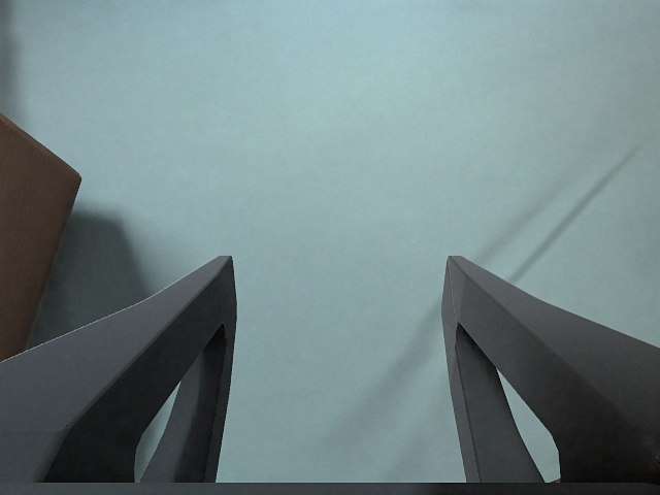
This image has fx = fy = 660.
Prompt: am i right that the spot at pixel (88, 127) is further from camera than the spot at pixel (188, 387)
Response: yep

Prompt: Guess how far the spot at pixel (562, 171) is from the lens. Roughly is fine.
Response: around 45 cm

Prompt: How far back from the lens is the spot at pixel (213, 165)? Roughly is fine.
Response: around 45 cm

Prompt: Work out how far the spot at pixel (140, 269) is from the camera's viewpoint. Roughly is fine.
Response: around 43 cm

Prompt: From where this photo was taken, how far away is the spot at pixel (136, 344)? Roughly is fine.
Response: around 8 cm

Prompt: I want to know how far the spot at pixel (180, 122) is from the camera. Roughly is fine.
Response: around 45 cm

